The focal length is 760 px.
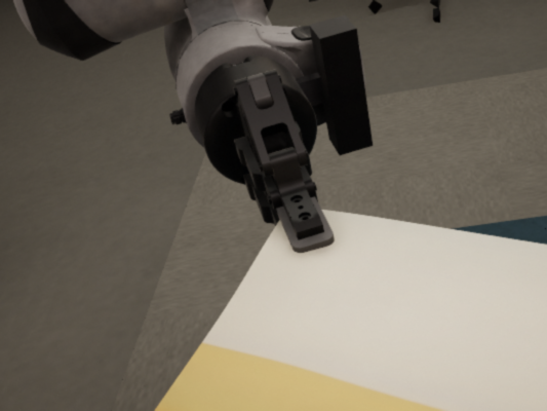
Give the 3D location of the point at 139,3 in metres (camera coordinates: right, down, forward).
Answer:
(-0.092, -0.139, 0.526)

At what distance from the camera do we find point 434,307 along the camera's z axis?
33.8cm

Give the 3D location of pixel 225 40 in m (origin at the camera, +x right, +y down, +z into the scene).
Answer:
(-0.033, -0.111, 0.516)

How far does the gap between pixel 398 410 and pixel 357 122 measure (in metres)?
0.269

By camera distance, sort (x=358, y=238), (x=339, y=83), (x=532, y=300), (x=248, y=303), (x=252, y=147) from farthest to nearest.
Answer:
(x=339, y=83) > (x=252, y=147) > (x=358, y=238) > (x=248, y=303) > (x=532, y=300)

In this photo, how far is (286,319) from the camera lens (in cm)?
34.6

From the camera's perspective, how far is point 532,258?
353 mm

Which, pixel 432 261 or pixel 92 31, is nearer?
pixel 432 261

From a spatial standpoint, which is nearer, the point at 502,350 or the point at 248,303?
the point at 502,350

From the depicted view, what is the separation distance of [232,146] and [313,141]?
0.054 m

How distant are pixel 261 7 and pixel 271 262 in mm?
250

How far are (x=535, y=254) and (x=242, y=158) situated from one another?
17.8 centimetres

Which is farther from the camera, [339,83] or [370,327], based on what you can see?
[339,83]

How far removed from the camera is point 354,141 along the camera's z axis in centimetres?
53.6

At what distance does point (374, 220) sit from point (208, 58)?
0.592 ft

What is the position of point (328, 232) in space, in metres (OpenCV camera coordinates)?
(0.028, 0.014, 0.387)

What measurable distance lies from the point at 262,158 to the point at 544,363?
17.6 cm

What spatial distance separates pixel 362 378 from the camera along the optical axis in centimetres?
31.2

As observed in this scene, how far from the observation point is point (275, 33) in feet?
1.723

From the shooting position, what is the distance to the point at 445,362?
31.2 centimetres

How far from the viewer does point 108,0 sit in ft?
1.699

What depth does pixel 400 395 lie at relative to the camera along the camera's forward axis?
0.991ft

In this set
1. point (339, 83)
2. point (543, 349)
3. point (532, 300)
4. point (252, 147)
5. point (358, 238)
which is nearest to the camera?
point (543, 349)
